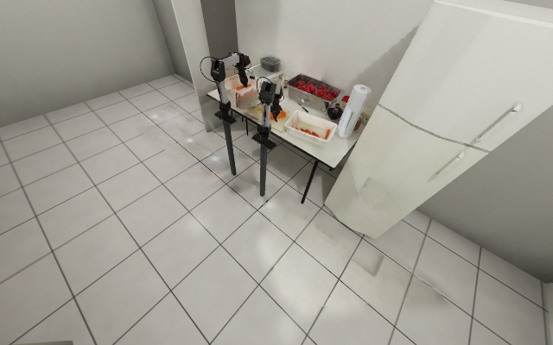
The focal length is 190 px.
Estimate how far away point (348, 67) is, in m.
1.794
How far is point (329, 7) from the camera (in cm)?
161.4
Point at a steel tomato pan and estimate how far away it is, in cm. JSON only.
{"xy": [297, 95], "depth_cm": 193.6}
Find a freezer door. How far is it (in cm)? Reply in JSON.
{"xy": [505, 61], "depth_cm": 73.6}
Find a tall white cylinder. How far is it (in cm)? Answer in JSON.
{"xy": [343, 126], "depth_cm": 159.8}
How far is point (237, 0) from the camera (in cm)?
210.6
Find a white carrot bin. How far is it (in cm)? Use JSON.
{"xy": [303, 117], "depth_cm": 174.4}
